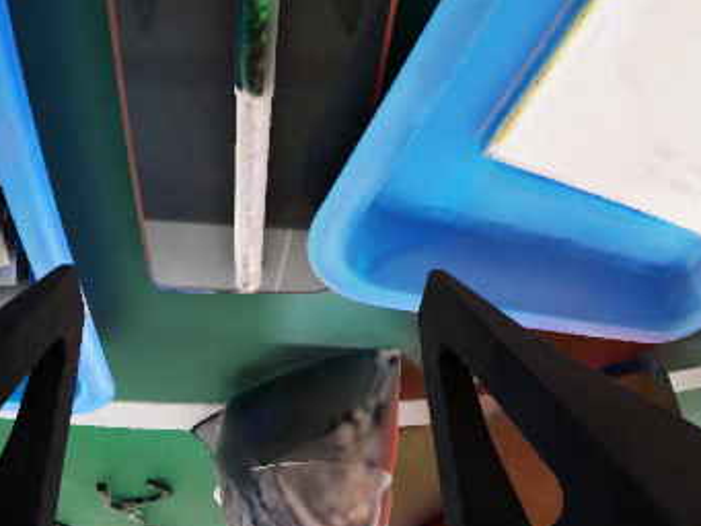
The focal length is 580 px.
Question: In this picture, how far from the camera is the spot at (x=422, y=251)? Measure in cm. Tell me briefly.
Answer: 20.1 cm or so.

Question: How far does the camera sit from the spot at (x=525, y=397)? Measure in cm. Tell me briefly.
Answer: Its depth is about 7.9 cm.

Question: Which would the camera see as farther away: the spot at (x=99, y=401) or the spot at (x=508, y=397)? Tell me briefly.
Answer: The spot at (x=99, y=401) is the more distant one.

